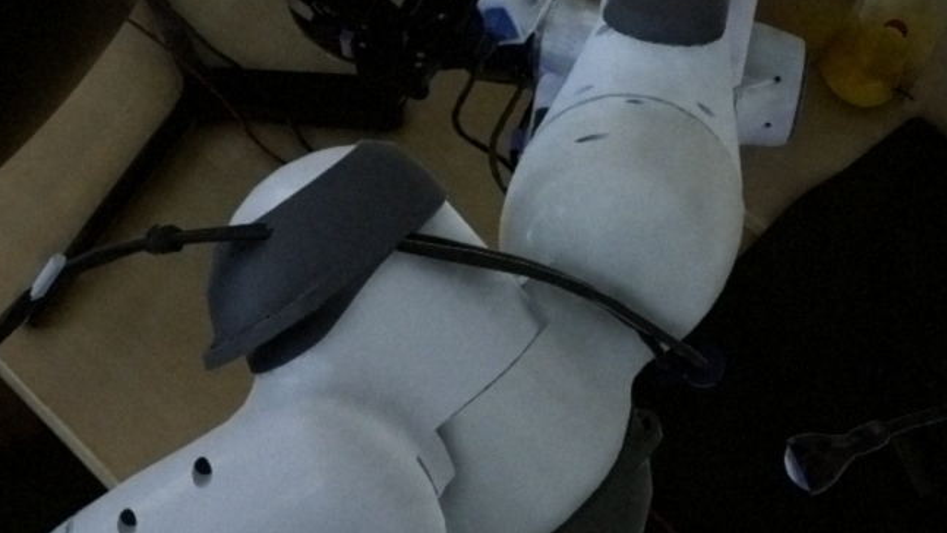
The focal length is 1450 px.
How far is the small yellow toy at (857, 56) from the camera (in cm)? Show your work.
Real size ≈ 8.0 cm
Opposite edges: (824, 47), (902, 69)
Apparent size = √((902 − 824)² + (69 − 47)²) = 81 px
Depth = focal length × real size ÷ apparent size = 1450 × 8.0 ÷ 81 = 143.2 cm
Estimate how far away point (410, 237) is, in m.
0.55
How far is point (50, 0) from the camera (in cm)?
94.5
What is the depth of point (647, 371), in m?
0.63
